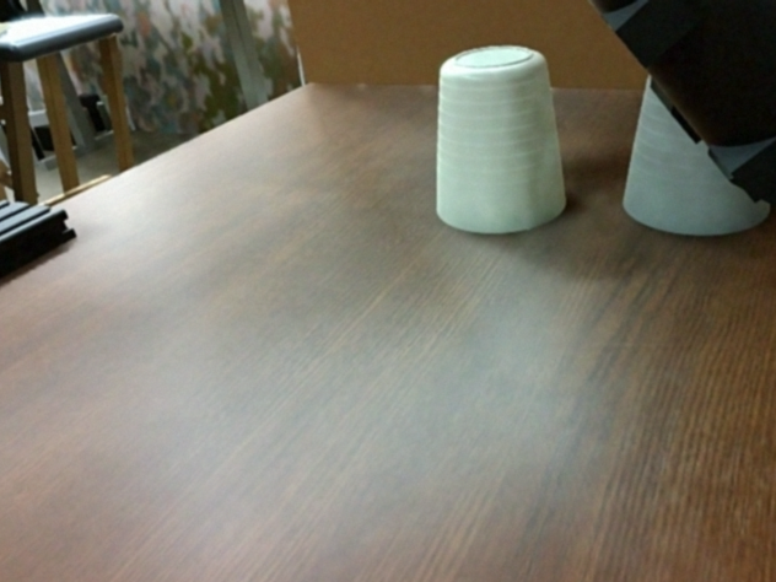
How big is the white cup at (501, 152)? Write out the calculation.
Real size ≈ 10.0 cm
Edges: (501, 46), (501, 232)
Size in the image = 232 - 46 = 186 px
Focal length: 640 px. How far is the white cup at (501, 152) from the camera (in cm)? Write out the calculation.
Distance from the camera = focal length · real size / size in the image = 640 · 10.0 / 186 = 34.4 cm
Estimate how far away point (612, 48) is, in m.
0.537
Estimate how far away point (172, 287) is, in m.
0.332
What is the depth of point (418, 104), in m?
0.572
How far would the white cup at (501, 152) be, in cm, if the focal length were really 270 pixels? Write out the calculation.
Distance from the camera = focal length · real size / size in the image = 270 · 10.0 / 186 = 14.5 cm
